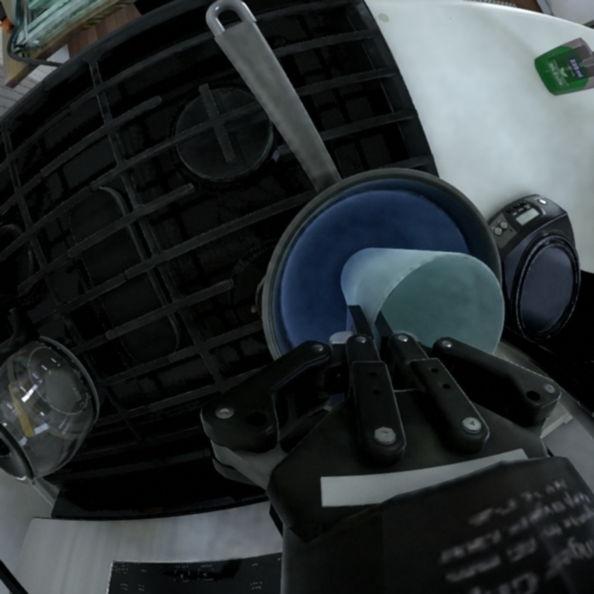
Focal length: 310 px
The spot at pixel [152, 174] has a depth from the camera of 31.3cm.
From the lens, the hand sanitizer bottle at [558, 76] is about 24.0cm away.
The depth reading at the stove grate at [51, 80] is 20.7cm.
